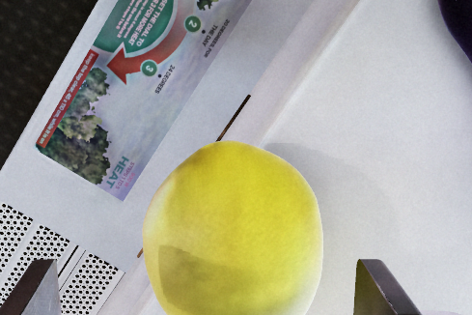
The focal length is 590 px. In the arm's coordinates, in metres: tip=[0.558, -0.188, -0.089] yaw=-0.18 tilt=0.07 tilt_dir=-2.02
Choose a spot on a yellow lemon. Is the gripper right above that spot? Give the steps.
Yellow lemon: pixel (228, 297)
Spot straight below the gripper: (207, 260)
Gap right in the image ≈ 0.007 m
Gap up in the image ≈ -0.012 m
Image right, in the arm's axes = (cos(yaw), sin(yaw)) = (cos(-0.18), sin(-0.18)) = (0.984, -0.179)
Image up, in the arm's axes = (-sin(yaw), cos(yaw)) = (0.179, 0.984)
Move = gap right × image right + gap up × image up = 0.007 × (0.984, -0.179) + (-0.012) × (0.179, 0.984) = (0.005, -0.013) m
New position = tip + move = (0.558, -0.188) + (0.005, -0.013) = (0.563, -0.201) m
Length of the move = √(0.005² + (-0.013)²) = 0.014 m
Lined up (within 0.02 m)? 0.014 < 0.02, so yes
